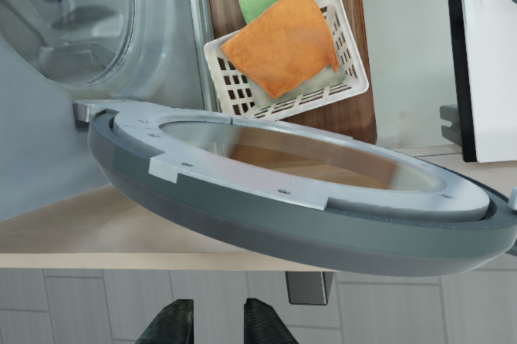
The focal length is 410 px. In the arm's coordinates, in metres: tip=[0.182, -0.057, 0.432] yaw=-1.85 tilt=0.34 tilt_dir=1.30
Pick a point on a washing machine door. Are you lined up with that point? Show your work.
Washing machine door: pixel (217, 159)
Going straight down, the gripper lands at: (324, 164)
Gap right in the picture ≈ -0.009 m
Gap up in the picture ≈ 0.064 m
Picture right, in the arm's axes = (cos(yaw), sin(yaw)) = (cos(-1.85), sin(-1.85)) = (-0.276, -0.961)
Picture up, in the arm's axes = (-sin(yaw), cos(yaw)) = (0.961, -0.276)
Move = gap right × picture right + gap up × picture up = -0.009 × (-0.276, -0.961) + 0.064 × (0.961, -0.276) = (0.064, -0.009) m
New position = tip + move = (0.182, -0.057) + (0.064, -0.009) = (0.246, -0.066) m
Distance to move = √(0.064² + (-0.009)²) = 0.065 m
Lined up (within 0.02 m)? 0.065 ≥ 0.02, so no
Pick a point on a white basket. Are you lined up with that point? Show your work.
White basket: pixel (332, 77)
Going straight down, the gripper lands at: (324, 164)
Gap right in the picture ≈ 0.014 m
Gap up in the picture ≈ 0.112 m
Picture right, in the arm's axes = (cos(yaw), sin(yaw)) = (cos(-1.85), sin(-1.85)) = (-0.276, -0.961)
Picture up, in the arm's axes = (-sin(yaw), cos(yaw)) = (0.961, -0.276)
Move = gap right × picture right + gap up × picture up = 0.014 × (-0.276, -0.961) + 0.112 × (0.961, -0.276) = (0.104, -0.044) m
New position = tip + move = (0.182, -0.057) + (0.104, -0.044) = (0.286, -0.101) m
Distance to move = √(0.104² + (-0.044)²) = 0.113 m
Lined up (within 0.02 m)? 0.113 ≥ 0.02, so no
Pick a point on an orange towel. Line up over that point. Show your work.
Orange towel: pixel (304, 31)
Going straight down, the gripper lands at: (324, 164)
Gap right in the picture ≈ -0.009 m
Gap up in the picture ≈ 0.155 m
Picture right, in the arm's axes = (cos(yaw), sin(yaw)) = (cos(-1.85), sin(-1.85)) = (-0.276, -0.961)
Picture up, in the arm's axes = (-sin(yaw), cos(yaw)) = (0.961, -0.276)
Move = gap right × picture right + gap up × picture up = -0.009 × (-0.276, -0.961) + 0.155 × (0.961, -0.276) = (0.151, -0.034) m
New position = tip + move = (0.182, -0.057) + (0.151, -0.034) = (0.333, -0.091) m
Distance to move = √(0.151² + (-0.034)²) = 0.155 m
Lined up already (within 0.02 m)? 0.155 ≥ 0.02, so no
